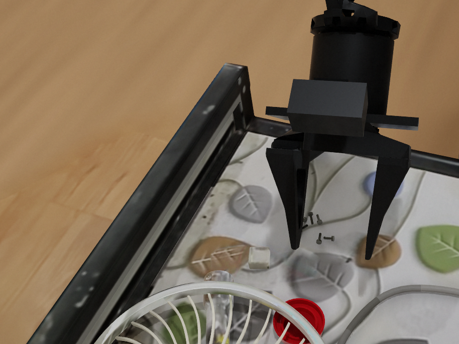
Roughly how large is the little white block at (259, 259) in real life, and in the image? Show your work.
Real span ~ 1.9 cm
Opposite edges: (259, 246), (259, 269)
Apparent span = 269 - 246 = 23 px
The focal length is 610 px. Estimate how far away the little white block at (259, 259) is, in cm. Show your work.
Depth = focal length * real span / apparent span = 610 * 1.9 / 23 = 50.4 cm
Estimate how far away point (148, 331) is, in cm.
44.1
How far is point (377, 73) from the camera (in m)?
0.412
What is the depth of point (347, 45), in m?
0.407
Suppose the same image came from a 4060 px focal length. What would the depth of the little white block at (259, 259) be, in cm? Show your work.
Depth = focal length * real span / apparent span = 4060 * 1.9 / 23 = 335.4 cm
